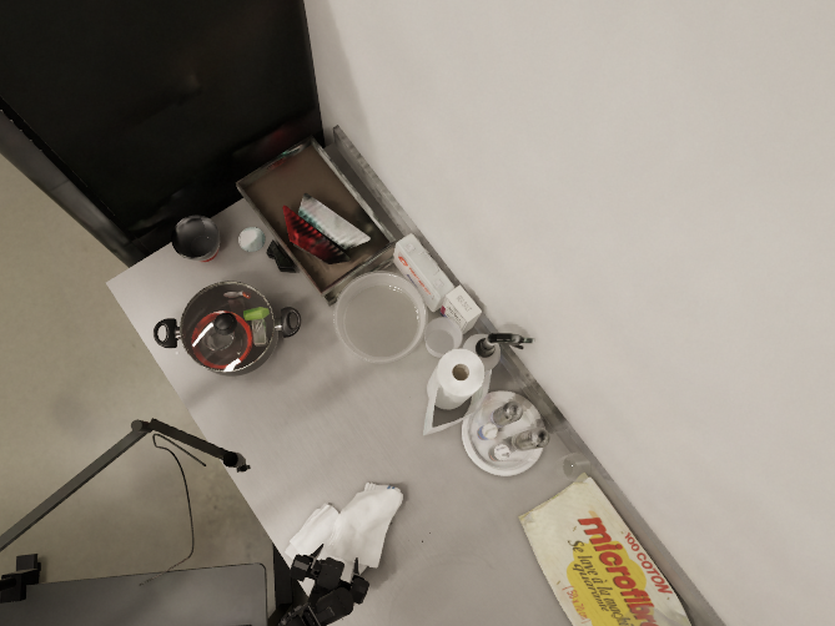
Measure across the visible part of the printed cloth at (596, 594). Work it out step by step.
Real size ~ 26.6 cm
Edge pixels: (566, 614), (652, 559)
Size in pixels = sqrt((652 - 566)**2 + (614 - 559)**2) = 102 px
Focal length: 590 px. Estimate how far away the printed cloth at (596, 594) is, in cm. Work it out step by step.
Depth = focal length * real size / size in pixels = 590 * 26.6 / 102 = 153.9 cm
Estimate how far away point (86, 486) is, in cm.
243.6
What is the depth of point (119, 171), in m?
1.45
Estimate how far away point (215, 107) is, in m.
1.48
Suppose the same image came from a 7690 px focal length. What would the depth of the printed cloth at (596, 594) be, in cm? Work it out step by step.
Depth = focal length * real size / size in pixels = 7690 * 26.6 / 102 = 2005.4 cm
